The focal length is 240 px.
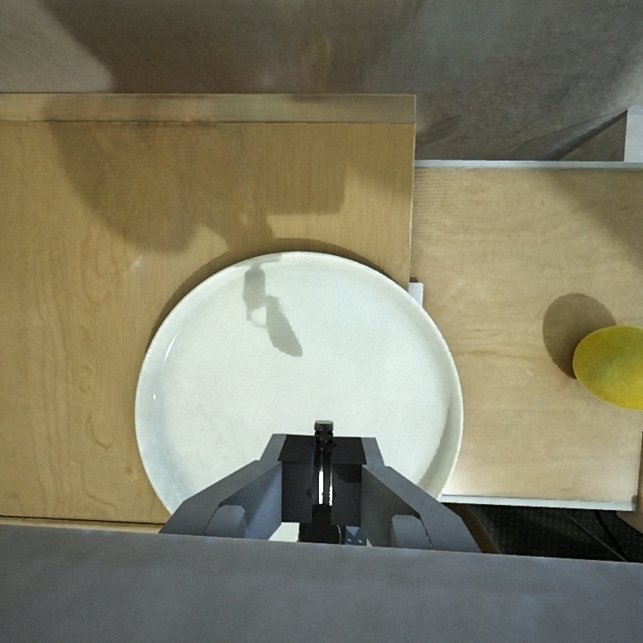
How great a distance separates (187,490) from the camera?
0.703 feet

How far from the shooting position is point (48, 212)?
0.708 ft

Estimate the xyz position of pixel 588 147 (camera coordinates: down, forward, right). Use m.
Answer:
(-0.259, 0.361, 0.398)

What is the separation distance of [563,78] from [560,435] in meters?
0.398

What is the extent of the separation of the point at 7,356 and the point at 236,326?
219 mm

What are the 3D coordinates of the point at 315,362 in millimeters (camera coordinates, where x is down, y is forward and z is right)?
(36, 209, -5)

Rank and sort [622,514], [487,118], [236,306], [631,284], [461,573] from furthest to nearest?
[487,118] → [622,514] → [631,284] → [236,306] → [461,573]

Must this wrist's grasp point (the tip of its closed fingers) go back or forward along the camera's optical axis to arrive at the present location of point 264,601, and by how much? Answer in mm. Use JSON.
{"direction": "back", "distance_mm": 59}

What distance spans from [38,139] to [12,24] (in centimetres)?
15.0

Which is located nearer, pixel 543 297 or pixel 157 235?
pixel 157 235

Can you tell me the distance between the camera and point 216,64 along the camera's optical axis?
0.274 m

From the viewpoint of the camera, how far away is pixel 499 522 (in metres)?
0.965

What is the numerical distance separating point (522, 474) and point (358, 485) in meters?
0.296

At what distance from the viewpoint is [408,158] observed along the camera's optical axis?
0.205m

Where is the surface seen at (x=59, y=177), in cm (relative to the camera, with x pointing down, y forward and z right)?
(-12.8, 21.4, -23.1)

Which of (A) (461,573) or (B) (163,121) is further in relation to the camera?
(B) (163,121)

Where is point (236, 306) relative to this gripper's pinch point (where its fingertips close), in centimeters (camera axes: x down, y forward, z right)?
(-6.0, 12.3, -7.4)

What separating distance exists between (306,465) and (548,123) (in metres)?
0.532

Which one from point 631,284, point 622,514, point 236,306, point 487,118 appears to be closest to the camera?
point 236,306

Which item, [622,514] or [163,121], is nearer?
[163,121]

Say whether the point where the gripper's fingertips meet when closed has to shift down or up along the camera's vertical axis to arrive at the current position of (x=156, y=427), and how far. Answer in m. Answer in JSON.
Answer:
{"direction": "down", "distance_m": 0.046}

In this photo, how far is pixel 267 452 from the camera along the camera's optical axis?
70 mm

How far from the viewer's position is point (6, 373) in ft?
0.735

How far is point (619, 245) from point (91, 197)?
500mm

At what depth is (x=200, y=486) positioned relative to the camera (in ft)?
0.708

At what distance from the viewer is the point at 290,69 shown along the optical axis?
0.277 meters

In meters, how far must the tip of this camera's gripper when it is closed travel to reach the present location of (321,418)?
0.131
